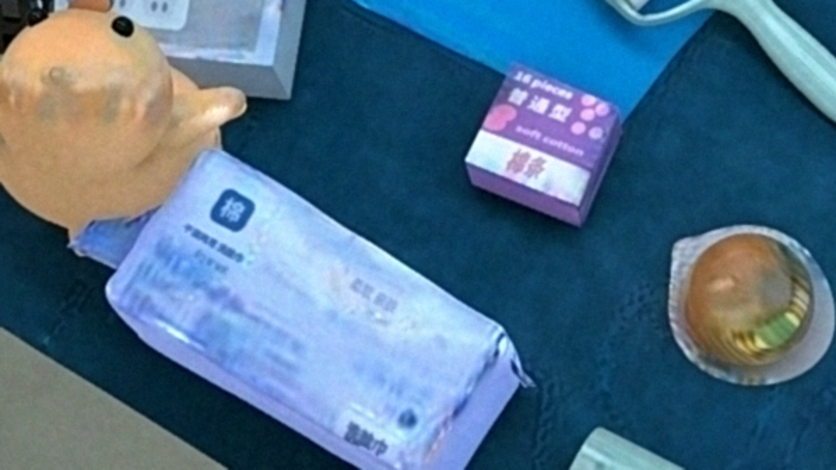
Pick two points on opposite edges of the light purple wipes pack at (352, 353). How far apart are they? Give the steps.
True size ≈ 22.2 cm
Edges: (139, 216), (483, 437)
Apparent size = √((483 - 139)² + (437 - 216)²) = 409 px
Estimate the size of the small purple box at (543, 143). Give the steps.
True size ≈ 7.7 cm
Edges: (485, 119), (606, 170)
Apparent size = √((606 - 485)² + (170 - 119)²) = 131 px
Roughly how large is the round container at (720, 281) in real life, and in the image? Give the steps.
True size ≈ 9.4 cm
Edges: (668, 304), (834, 304)
Apparent size = 834 - 668 = 166 px
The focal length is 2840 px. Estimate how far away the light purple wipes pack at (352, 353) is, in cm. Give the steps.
Distance = focal length × true size / apparent size = 2840 × 22.2 / 409 = 154.2 cm
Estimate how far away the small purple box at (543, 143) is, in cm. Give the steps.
Distance = focal length × true size / apparent size = 2840 × 7.7 / 131 = 166.9 cm
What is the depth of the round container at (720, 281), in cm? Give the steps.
Distance = focal length × true size / apparent size = 2840 × 9.4 / 166 = 160.8 cm
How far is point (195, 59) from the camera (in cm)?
162.9
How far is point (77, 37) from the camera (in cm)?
147.9
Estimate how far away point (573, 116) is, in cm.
161.7
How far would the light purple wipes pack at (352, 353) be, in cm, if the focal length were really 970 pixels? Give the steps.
Distance = focal length × true size / apparent size = 970 × 22.2 / 409 = 52.7 cm
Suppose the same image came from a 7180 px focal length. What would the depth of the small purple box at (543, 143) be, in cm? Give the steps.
Distance = focal length × true size / apparent size = 7180 × 7.7 / 131 = 422.0 cm
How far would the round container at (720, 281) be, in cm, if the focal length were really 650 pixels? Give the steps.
Distance = focal length × true size / apparent size = 650 × 9.4 / 166 = 36.8 cm
